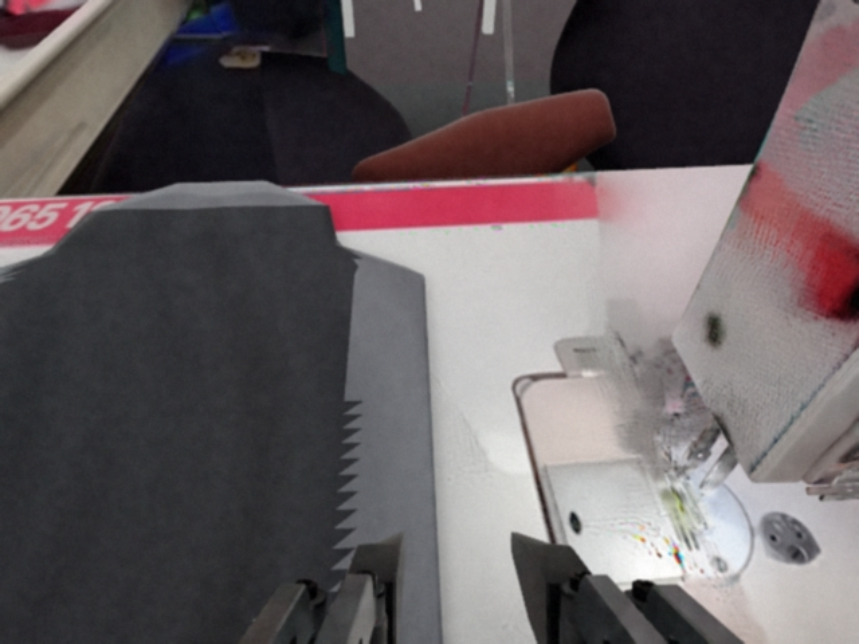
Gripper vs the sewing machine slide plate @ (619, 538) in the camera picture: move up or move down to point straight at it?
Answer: down
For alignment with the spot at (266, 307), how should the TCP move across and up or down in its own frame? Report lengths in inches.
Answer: 4.7 left, 3.7 up
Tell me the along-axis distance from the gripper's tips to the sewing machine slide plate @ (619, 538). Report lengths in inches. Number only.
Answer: 2.8
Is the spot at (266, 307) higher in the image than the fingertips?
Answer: yes
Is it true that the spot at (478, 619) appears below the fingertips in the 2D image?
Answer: yes
